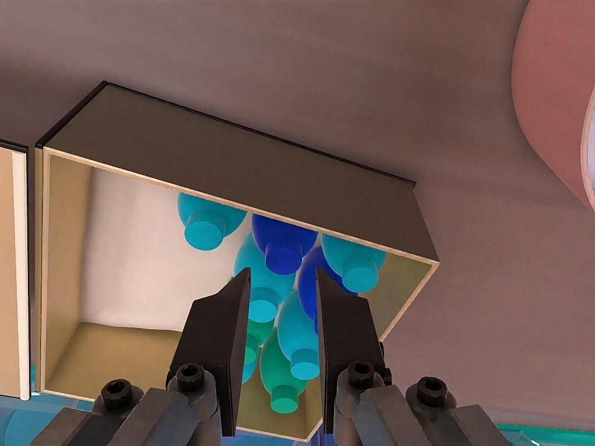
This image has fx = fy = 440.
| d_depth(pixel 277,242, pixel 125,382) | 7 centimeters. |
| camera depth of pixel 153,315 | 23 centimeters. |
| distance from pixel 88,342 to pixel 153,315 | 3 centimeters. |
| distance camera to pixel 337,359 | 9 centimeters. |
